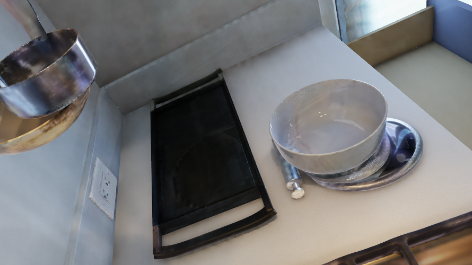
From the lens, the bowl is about 0.592 metres away.
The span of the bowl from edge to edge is 0.175 metres.
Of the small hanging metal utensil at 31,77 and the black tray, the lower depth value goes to the small hanging metal utensil.
